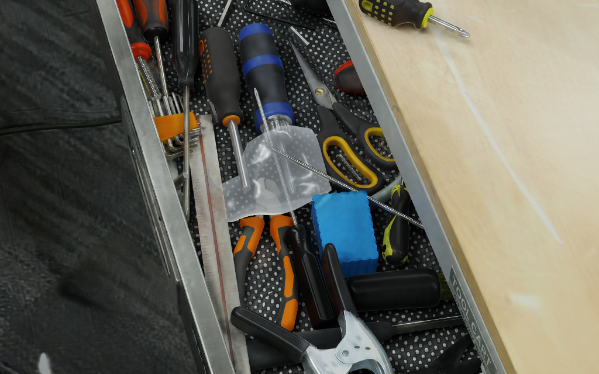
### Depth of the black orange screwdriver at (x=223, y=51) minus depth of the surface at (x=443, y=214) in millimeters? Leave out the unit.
206

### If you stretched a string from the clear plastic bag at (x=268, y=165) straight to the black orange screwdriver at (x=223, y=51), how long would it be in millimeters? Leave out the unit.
132

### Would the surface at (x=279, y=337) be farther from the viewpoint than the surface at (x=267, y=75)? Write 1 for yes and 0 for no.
0

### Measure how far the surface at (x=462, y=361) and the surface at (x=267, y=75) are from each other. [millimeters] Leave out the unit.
312

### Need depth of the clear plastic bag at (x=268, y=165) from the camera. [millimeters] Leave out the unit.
1230

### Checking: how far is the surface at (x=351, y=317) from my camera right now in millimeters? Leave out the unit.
1123

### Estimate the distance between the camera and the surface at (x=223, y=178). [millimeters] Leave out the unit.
1257

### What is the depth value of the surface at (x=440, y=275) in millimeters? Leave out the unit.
1175

